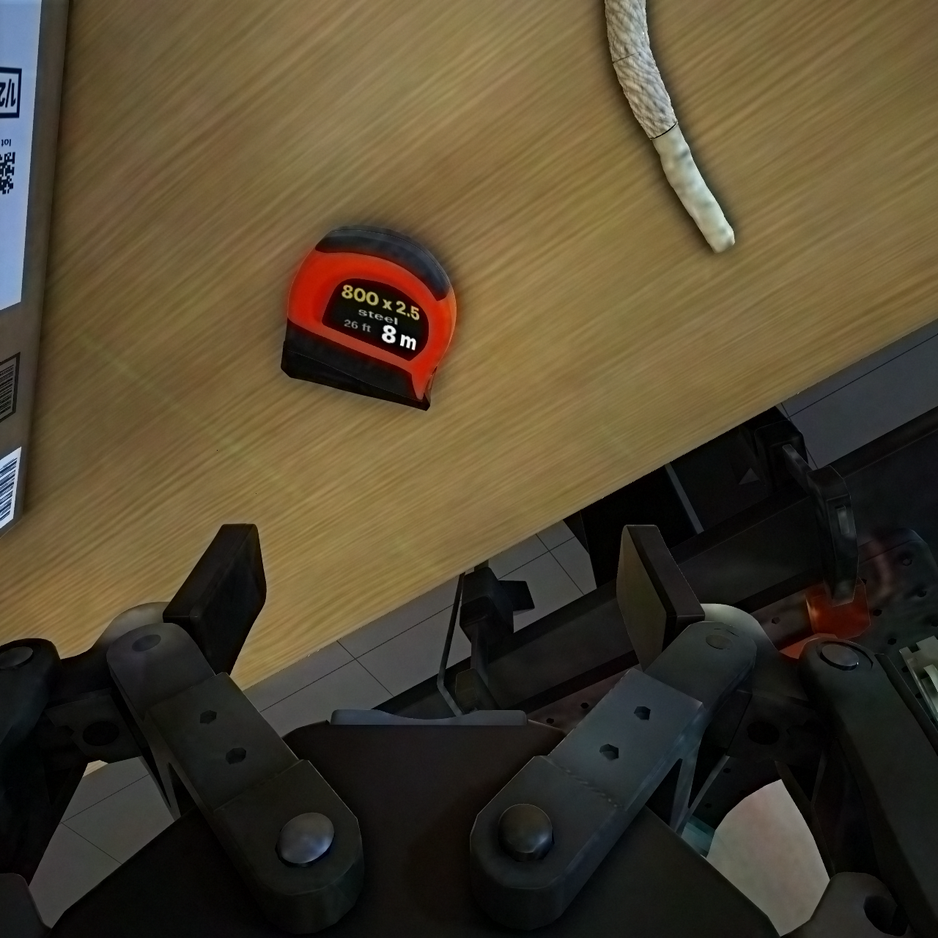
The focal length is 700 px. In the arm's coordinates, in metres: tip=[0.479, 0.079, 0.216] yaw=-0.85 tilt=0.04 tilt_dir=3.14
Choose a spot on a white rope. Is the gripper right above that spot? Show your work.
White rope: at (638, 67)
Going straight down, the gripper lands at: (467, 308)
Error right in the image ≈ 0.074 m
Error up in the image ≈ 0.109 m
Image right, in the arm's axes = (cos(yaw), sin(yaw)) = (cos(-0.85), sin(-0.85)) = (0.660, -0.751)
Image up, in the arm's axes = (-sin(yaw), cos(yaw)) = (0.751, 0.660)
Move = error right * image right + error up * image up = 0.074 * (0.660, -0.751) + 0.109 * (0.751, 0.660) = (0.131, 0.016) m
Target = tip + move = (0.479, 0.079) + (0.131, 0.016) = (0.610, 0.095) m
Distance to move = sqrt(0.131^2 + 0.016^2) = 0.132 m
Lined up (within 0.02 m)? 0.132 >= 0.02, so no
